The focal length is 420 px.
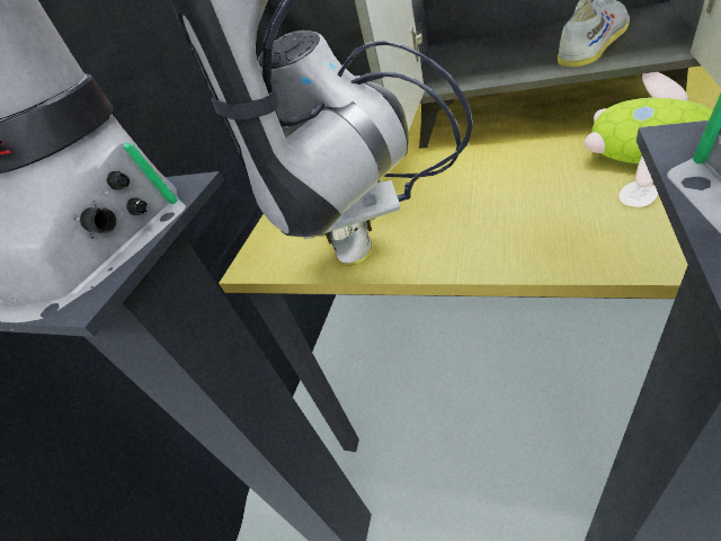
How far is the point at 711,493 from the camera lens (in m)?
0.394

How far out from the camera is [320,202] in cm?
40.2

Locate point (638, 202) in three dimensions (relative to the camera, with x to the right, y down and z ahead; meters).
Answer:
(0.432, -0.106, 0.653)

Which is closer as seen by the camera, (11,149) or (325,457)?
(11,149)

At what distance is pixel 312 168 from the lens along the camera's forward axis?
15.51 inches

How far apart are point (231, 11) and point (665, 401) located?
1.683ft

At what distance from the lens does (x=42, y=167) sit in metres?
0.356

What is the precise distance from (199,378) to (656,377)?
508 mm

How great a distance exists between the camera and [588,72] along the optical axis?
2.468 feet

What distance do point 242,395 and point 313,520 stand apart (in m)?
0.427

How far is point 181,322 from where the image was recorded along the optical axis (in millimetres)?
485

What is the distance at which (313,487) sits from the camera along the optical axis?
0.799 meters

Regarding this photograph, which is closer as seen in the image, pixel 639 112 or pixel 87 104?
pixel 87 104

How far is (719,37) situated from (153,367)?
90.7 cm

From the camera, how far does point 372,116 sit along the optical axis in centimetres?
41.2

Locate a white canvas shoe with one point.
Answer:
(597, 15)

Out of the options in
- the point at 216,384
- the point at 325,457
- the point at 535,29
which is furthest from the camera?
the point at 535,29

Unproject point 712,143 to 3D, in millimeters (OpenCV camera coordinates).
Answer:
(233, -84, 278)
